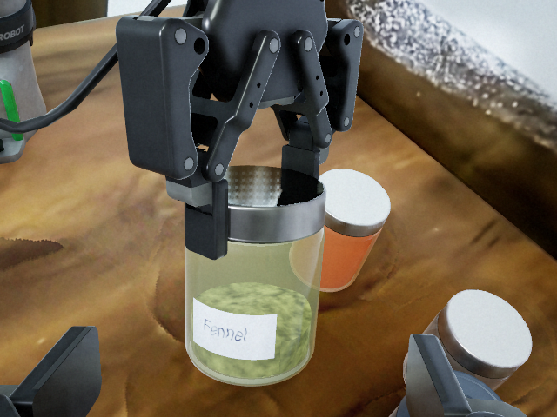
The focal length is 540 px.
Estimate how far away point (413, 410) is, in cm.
14.2
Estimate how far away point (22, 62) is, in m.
0.554
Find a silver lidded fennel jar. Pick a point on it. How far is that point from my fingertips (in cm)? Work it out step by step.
Where the fingertips would meet: at (255, 338), depth ≈ 16.7 cm
Silver lidded fennel jar: at (249, 339), depth ≈ 26.1 cm
Forward = object depth - fingertip depth = 26.1 - 16.7 = 9.4 cm
Right of the fingertips ≈ -0.7 cm
Down from the fingertips ≈ 2.3 cm
Straight-line distance = √(forward² + right² + down²) = √(9.4² + (-0.7)² + 2.3²) = 9.7 cm
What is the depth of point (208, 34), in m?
0.211
